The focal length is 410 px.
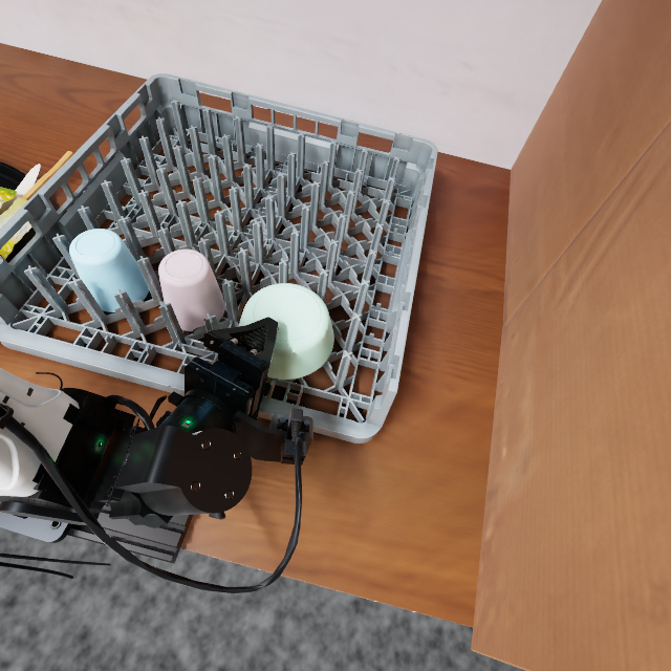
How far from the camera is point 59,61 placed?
837 millimetres

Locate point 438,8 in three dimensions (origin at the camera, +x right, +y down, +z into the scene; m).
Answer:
(0.162, -0.512, 0.636)

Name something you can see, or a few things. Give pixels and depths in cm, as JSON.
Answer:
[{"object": "grey dishwasher rack", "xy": [28, 280], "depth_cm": 53.3}]

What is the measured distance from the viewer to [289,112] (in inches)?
26.53

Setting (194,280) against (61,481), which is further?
(194,280)

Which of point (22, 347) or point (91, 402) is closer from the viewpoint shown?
point (91, 402)

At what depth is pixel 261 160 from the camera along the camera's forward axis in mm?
638

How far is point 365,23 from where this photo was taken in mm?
674

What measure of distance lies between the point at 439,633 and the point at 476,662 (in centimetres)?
10.4

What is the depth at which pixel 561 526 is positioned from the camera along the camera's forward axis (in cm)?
32.0

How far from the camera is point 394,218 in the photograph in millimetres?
686

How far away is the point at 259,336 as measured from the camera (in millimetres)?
409

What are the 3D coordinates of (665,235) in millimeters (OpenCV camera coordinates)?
(246, -75, 303)

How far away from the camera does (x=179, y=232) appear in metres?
0.62

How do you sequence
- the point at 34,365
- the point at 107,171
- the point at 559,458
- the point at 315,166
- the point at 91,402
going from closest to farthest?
1. the point at 91,402
2. the point at 559,458
3. the point at 34,365
4. the point at 107,171
5. the point at 315,166

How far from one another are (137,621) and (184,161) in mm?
1048

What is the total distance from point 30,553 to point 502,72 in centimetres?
148.6

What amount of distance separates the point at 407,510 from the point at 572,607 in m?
0.20
